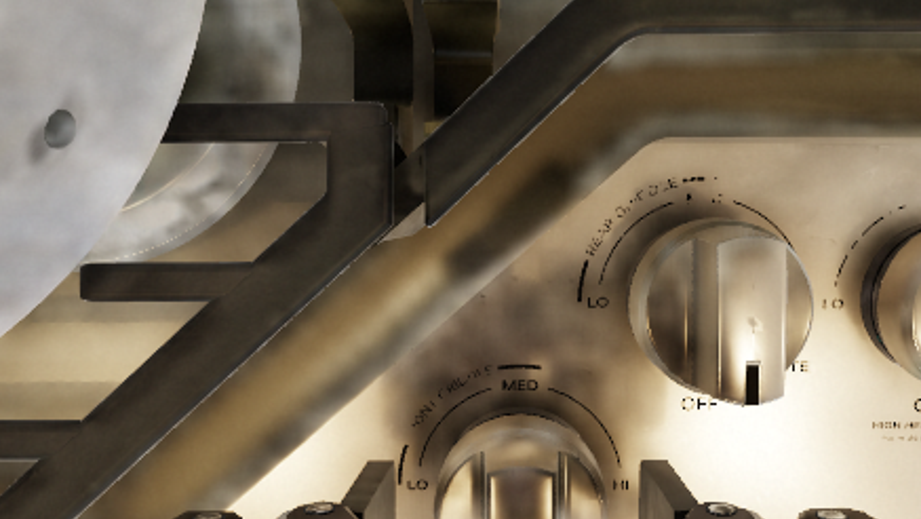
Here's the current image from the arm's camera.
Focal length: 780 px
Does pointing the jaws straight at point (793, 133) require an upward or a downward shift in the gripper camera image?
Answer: Up.
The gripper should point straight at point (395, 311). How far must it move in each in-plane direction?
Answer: Left 1.3 inches, then up 1.8 inches.
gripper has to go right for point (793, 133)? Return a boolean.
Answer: True
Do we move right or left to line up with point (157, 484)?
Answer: Left.
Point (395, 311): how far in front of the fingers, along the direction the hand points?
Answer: 0.8 inches.
